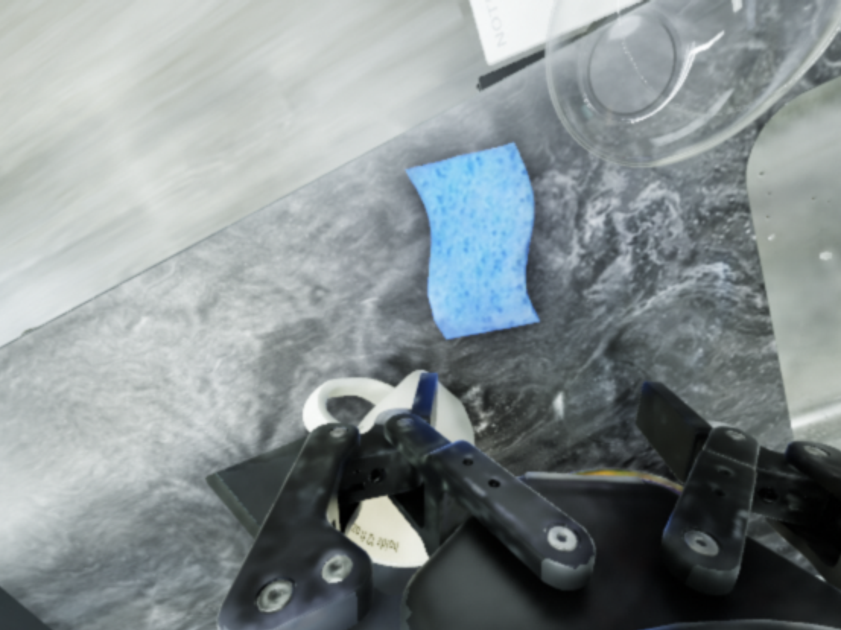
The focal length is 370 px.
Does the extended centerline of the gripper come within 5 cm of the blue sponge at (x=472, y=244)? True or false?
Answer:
False
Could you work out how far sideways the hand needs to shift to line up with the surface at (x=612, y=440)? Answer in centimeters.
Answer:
9.6 to the right
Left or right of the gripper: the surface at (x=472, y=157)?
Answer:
left
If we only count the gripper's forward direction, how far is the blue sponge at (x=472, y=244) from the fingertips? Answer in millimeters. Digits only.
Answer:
93
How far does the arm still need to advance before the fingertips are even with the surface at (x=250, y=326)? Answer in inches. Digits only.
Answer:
4.8
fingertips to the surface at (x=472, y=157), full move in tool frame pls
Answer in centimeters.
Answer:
2.8 to the left, then 10.9 up, then 9.2 forward
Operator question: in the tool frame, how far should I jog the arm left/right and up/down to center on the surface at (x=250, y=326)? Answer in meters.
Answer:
0.205 to the left, then 0.010 down
